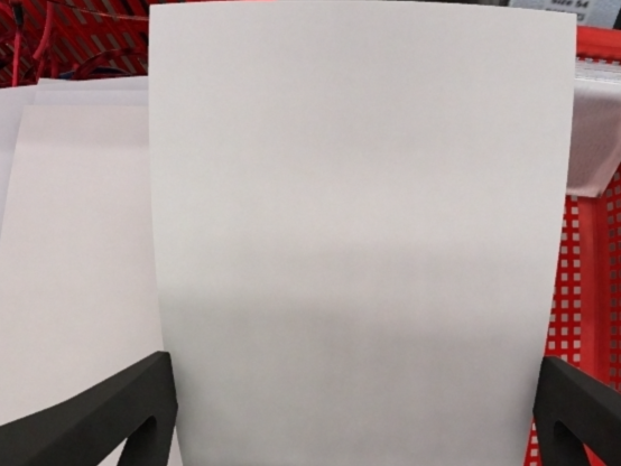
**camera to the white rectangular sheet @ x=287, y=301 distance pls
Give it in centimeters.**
About 10.6 cm.

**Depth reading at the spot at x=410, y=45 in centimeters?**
About 9.0 cm.

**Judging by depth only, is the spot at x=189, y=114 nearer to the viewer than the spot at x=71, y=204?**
Yes.

